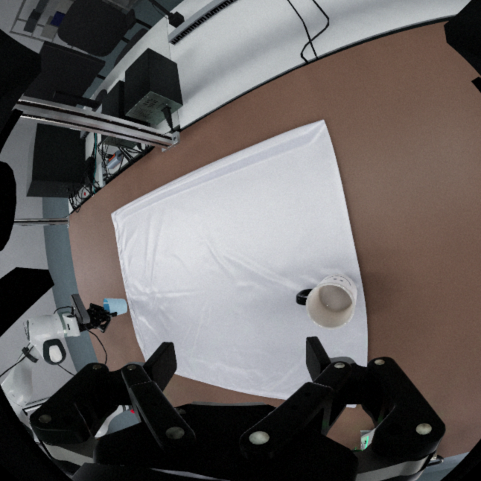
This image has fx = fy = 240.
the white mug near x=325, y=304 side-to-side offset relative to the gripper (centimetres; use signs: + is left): -16.5
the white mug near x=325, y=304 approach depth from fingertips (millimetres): 347
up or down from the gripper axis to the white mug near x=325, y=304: down
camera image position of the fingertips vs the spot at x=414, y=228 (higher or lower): lower
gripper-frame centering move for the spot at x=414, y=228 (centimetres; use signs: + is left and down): (-33.4, -8.3)
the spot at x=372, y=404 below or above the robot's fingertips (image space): below
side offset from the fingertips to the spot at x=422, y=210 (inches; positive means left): -13.8
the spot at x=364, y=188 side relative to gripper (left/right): right
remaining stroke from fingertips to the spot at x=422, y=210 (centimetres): 24.4
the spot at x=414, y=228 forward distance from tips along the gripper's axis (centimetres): 25.6
